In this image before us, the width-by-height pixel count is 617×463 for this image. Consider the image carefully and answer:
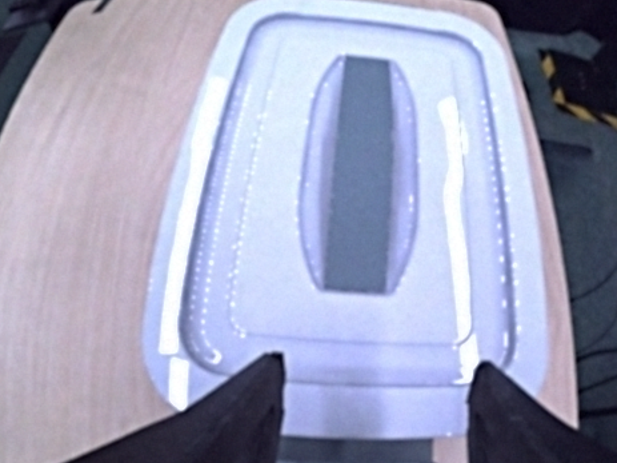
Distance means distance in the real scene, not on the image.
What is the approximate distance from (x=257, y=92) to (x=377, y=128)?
69 mm

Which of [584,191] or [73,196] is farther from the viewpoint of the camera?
[584,191]

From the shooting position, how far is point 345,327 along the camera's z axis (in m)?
0.144

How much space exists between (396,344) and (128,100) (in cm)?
35.1

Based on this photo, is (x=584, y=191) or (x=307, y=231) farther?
(x=584, y=191)

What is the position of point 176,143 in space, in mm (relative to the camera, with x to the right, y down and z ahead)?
(-121, -78, 330)

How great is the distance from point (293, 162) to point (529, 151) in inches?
10.72

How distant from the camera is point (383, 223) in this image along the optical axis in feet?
0.486

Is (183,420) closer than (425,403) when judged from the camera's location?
Yes

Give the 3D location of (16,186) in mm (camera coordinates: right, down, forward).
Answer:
(-309, -46, 322)

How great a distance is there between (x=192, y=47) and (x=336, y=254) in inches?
13.29

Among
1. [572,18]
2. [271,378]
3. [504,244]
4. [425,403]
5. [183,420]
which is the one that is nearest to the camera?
[183,420]

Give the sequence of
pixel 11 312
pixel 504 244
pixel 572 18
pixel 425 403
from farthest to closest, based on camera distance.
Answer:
1. pixel 572 18
2. pixel 11 312
3. pixel 504 244
4. pixel 425 403

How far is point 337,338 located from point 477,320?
0.059 metres

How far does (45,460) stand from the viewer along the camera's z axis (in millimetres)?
233

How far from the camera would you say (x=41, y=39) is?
1259 millimetres

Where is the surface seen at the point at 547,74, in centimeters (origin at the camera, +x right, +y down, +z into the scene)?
(85.0, -58.9, 112.3)

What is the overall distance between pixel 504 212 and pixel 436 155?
0.042 meters

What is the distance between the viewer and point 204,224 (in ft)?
0.539

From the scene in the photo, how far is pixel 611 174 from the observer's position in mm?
974

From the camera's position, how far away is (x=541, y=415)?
0.055 meters

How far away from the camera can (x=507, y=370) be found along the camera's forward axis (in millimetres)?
132

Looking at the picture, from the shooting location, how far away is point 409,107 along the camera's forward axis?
0.590ft
